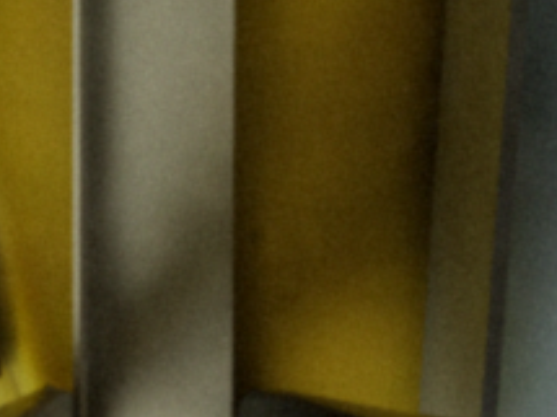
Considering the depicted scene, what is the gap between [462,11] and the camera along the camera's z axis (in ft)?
0.41

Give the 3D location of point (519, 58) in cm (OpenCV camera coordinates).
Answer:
(3.3, -2.2, 10.5)

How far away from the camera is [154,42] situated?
100mm

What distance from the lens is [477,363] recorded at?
0.10 meters

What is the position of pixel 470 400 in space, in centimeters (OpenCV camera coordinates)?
(3.0, 3.5, 10.2)

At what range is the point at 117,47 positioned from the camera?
0.10 meters

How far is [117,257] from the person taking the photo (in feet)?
0.30

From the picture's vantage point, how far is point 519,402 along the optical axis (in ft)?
0.40

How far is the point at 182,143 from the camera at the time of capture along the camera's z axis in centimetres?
9.9

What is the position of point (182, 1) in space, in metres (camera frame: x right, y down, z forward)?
(-0.021, -0.039, 0.102)

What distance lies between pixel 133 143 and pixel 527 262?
0.274ft

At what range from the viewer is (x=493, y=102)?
108 mm

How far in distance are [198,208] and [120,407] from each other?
4.2 centimetres

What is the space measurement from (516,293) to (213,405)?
2.64 inches

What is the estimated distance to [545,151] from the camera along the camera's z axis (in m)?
0.13
